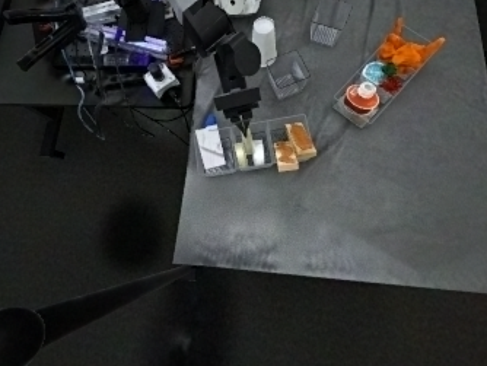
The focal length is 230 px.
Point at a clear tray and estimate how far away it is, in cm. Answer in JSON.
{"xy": [276, 72], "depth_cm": 73.4}
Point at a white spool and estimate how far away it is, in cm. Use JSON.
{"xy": [232, 2], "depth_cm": 79.1}
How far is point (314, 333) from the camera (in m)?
1.259
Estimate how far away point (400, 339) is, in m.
1.231
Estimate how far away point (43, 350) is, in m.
1.314
